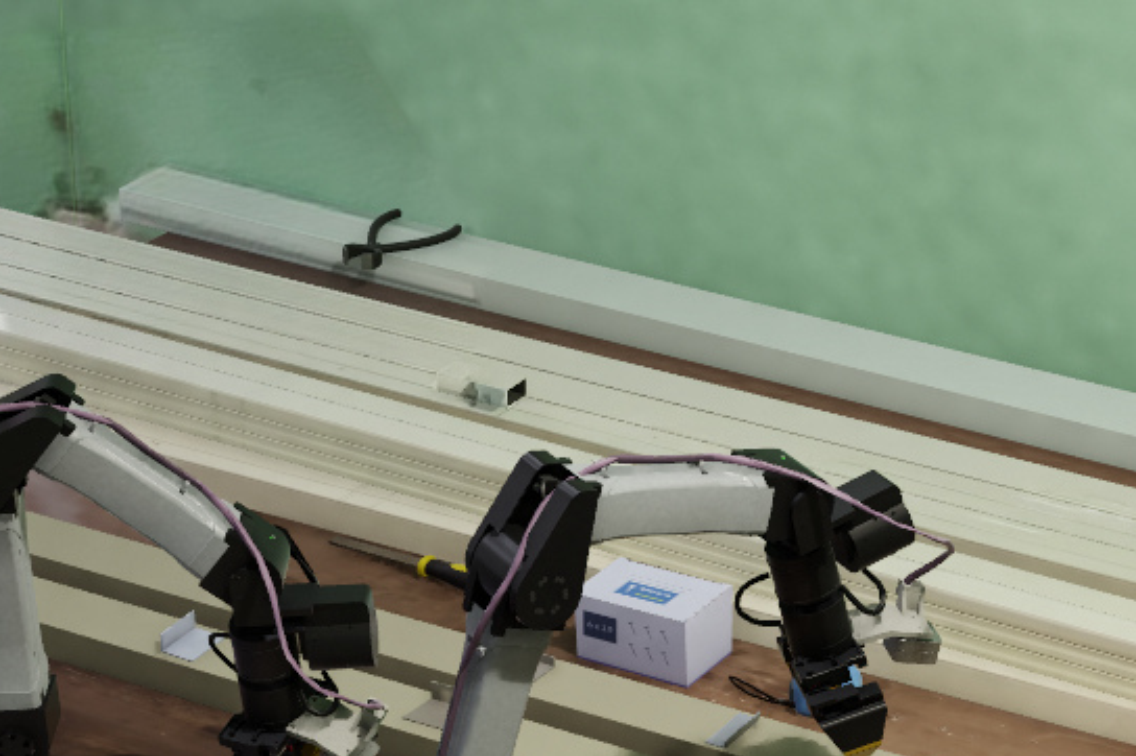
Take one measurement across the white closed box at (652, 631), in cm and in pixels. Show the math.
True span ≈ 11.1 cm
Edges: (641, 676), (668, 570)
Span in the image = √((668 − 641)² + (676 − 570)²) = 109 px
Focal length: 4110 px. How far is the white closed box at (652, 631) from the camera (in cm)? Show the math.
Depth = focal length × true span ÷ span in the image = 4110 × 11.1 ÷ 109 = 418.5 cm
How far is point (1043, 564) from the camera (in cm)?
414.1
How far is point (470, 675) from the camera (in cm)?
339.7
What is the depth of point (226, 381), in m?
4.38
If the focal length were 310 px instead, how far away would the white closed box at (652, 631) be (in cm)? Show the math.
Depth = focal length × true span ÷ span in the image = 310 × 11.1 ÷ 109 = 31.6 cm
